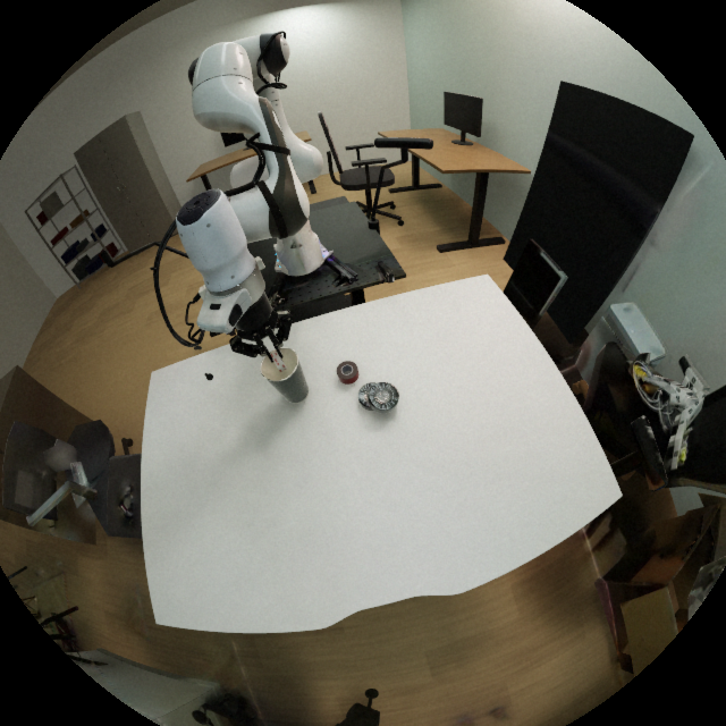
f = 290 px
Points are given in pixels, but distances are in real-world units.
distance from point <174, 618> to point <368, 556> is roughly 0.532 meters
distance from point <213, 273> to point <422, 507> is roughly 0.560 meters
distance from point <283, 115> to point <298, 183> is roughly 0.350 meters
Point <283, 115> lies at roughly 0.488 meters from the camera.
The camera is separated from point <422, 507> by 0.524 meters.
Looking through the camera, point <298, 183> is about 0.374 meters away.
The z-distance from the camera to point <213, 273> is 0.348 meters.
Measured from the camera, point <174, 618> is 0.382 meters away.
